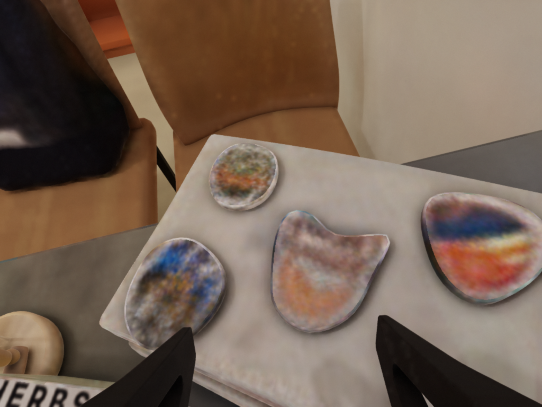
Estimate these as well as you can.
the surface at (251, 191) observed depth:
198 mm
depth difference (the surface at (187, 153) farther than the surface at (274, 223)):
556 mm
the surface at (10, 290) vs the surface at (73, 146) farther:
the surface at (73, 146)
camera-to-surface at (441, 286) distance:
161 mm
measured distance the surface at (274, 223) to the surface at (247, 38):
608 mm
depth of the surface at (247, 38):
667 mm
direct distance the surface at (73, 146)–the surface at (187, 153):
238 mm
